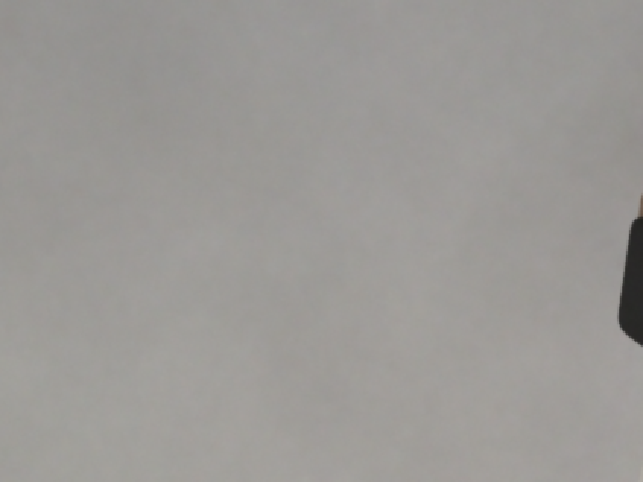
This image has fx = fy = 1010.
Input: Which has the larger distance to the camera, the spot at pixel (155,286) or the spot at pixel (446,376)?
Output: the spot at pixel (446,376)
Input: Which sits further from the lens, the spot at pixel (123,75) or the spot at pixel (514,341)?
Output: the spot at pixel (514,341)
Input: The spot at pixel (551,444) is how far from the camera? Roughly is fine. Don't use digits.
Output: forty-two centimetres
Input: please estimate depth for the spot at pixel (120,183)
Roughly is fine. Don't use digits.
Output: thirty-one centimetres
